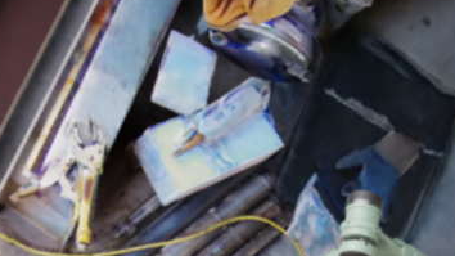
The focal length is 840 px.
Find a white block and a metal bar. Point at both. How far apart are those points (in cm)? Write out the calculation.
White block: pixel (233, 149), depth ≈ 157.6 cm
Metal bar: pixel (238, 197), depth ≈ 169.9 cm
Difference in the image plane ≈ 8.3 cm
Depth difference = 169.9 - 157.6 = 12.3 cm
Straight-line distance = √(difference in the image plane² + depth difference²) = √(8.3² + 12.3²) = 14.8 cm
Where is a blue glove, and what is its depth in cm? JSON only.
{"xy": [401, 148], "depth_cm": 188.1}
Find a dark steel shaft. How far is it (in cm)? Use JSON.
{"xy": [233, 239], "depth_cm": 167.9}
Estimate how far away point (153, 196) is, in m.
1.68
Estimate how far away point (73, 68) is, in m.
1.42
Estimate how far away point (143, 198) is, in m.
1.67
